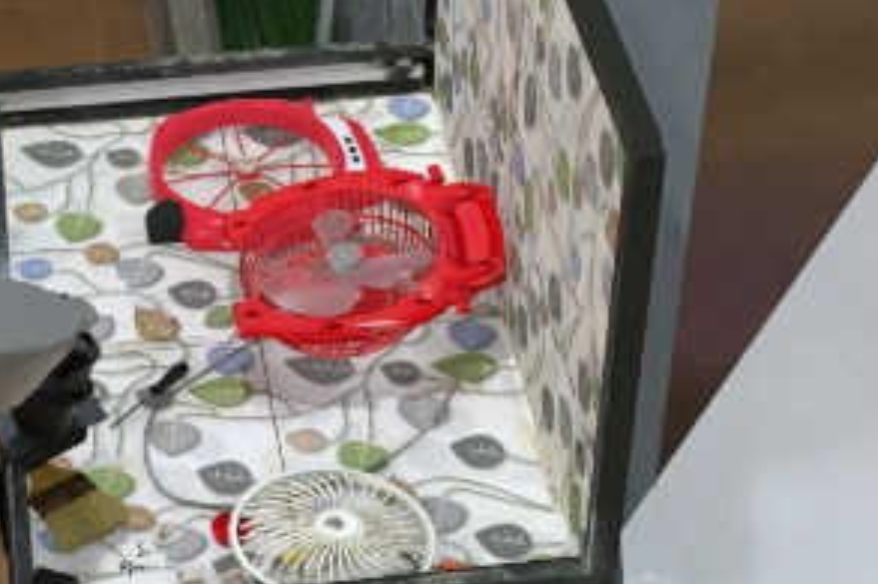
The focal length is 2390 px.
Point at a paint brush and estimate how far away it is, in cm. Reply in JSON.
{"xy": [52, 486], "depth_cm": 225.1}
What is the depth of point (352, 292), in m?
2.392
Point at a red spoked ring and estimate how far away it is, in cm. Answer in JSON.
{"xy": [169, 208], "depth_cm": 255.7}
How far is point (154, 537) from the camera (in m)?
2.239
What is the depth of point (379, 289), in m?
2.411
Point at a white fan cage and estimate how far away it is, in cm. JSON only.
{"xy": [337, 531], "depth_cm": 219.9}
